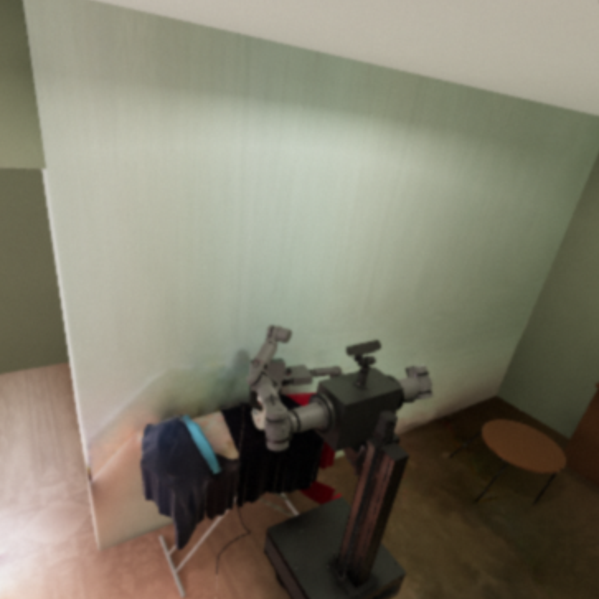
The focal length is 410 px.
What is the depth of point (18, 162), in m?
1.396
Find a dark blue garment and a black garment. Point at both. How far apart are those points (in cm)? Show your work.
Dark blue garment: at (174, 497), depth: about 181.0 cm
Black garment: at (221, 481), depth: about 191.6 cm
Gap in the image plane: about 20.4 cm
Depth gap = 191.6 - 181.0 = 10.6 cm
Straight-line distance = sqrt(gap in the image plane^2 + depth gap^2) = sqrt(20.4^2 + 10.6^2) = 23.0 cm
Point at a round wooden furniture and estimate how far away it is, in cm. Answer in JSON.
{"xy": [525, 452], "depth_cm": 281.5}
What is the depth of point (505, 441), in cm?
290.7
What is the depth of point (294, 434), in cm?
214.9
